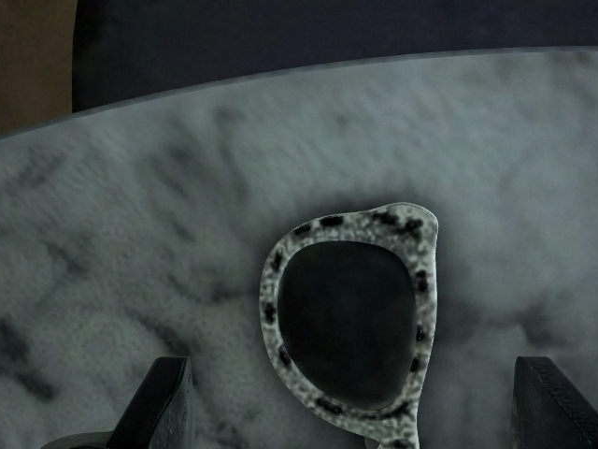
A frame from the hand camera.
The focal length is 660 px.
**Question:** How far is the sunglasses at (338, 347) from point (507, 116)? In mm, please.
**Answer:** 71 millimeters

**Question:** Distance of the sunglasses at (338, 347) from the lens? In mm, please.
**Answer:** 162 millimeters

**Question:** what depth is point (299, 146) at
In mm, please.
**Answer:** 168 millimeters

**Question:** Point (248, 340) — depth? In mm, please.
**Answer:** 179 millimeters

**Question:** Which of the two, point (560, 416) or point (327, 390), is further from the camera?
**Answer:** Point (327, 390)

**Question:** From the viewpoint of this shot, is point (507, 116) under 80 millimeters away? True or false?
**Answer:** False

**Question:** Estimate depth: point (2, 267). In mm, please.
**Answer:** 175 millimeters

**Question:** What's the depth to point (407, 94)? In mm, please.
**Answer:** 165 millimeters

